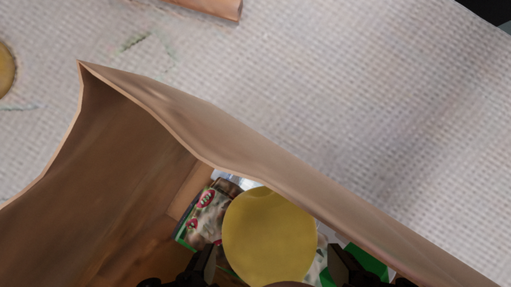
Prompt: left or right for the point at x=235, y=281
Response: left

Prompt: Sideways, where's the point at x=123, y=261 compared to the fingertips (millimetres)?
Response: 130 to the left

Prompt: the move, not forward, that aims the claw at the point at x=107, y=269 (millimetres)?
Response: 134 to the left; 18 down

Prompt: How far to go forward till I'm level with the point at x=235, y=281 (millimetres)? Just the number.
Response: 77

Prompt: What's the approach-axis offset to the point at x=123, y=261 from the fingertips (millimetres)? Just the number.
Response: 21

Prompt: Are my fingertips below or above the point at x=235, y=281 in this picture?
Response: above

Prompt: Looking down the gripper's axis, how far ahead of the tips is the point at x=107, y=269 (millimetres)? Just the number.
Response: 7

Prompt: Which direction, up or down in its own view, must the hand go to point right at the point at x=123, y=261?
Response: down

